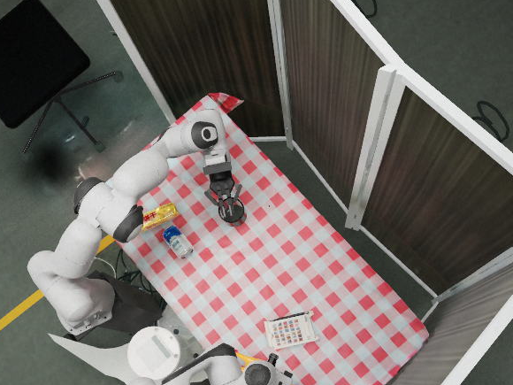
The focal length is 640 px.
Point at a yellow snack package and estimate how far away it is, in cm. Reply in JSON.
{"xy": [149, 219], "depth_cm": 228.1}
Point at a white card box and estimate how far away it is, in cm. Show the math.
Location: (292, 333)
Endpoints: (267, 336), (313, 325)
Size in the image = sqrt((313 - 267)^2 + (336 - 325)^2) = 47 px
Real size: about 16.1 cm
Distance from the camera = focal length * real size / size in the image = 640 * 16.1 / 47 = 219.2 cm
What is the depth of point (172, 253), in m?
2.293
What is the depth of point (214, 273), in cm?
226.9
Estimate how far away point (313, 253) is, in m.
2.233
